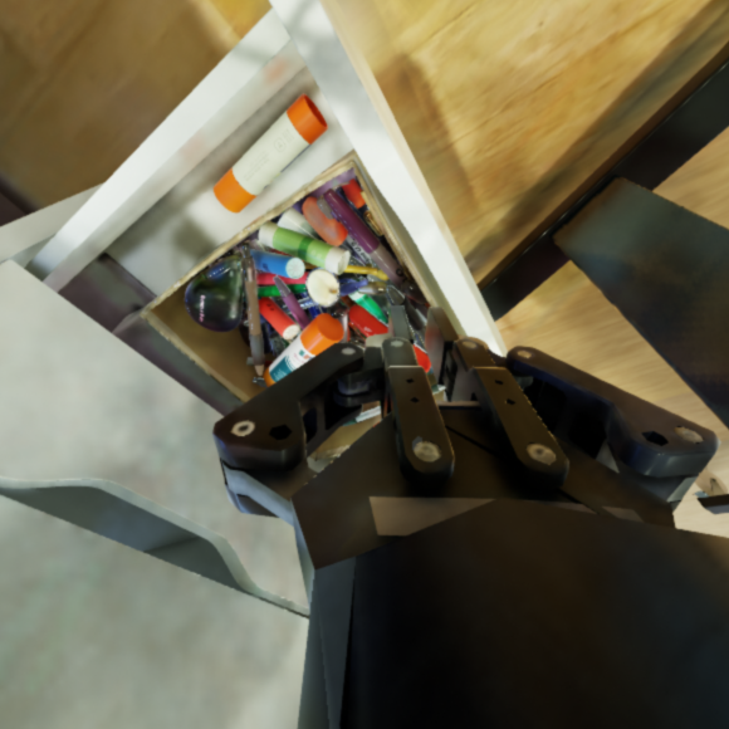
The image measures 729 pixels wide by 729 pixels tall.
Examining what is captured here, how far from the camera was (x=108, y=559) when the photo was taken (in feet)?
0.633

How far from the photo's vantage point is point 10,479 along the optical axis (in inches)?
6.50

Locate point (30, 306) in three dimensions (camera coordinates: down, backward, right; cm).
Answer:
(-3.5, -19.6, -19.5)

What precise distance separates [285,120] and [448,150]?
0.413 meters

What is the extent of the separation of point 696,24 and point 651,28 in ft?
0.186

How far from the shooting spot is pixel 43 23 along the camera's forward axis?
0.466 meters

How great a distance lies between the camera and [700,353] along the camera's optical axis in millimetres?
269

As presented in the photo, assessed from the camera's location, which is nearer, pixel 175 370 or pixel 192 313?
pixel 192 313

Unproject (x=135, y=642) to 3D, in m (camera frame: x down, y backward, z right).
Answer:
(0.150, -0.191, -0.125)

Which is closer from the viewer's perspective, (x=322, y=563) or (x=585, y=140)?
(x=322, y=563)

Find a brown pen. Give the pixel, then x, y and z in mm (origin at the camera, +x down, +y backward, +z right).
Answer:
[248, 275], at (-68, -256, -89)

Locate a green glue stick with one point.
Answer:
(279, 240)

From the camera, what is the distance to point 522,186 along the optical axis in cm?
58.2

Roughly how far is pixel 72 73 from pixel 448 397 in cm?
76.7

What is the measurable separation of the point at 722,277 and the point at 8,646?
0.506 meters

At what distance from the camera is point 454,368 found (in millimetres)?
129

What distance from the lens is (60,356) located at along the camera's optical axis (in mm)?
200

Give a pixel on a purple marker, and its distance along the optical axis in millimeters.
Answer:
[387,265], 257 millimeters

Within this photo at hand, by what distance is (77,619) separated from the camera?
0.174 metres

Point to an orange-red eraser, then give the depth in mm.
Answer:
[317,218], 251 mm

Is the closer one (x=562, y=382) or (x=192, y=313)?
(x=562, y=382)
